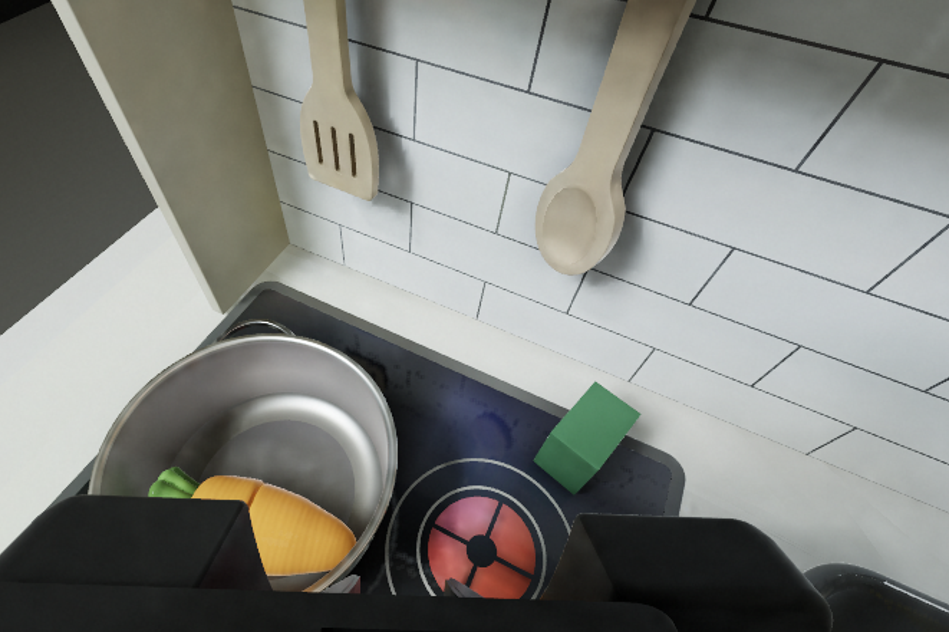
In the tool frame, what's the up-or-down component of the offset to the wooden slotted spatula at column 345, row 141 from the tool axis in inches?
up: 4.9
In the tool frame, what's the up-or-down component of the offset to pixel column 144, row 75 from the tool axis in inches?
up: 5.9
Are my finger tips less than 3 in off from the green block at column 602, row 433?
Nope
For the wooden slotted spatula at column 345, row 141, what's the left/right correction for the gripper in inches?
left: 1.1
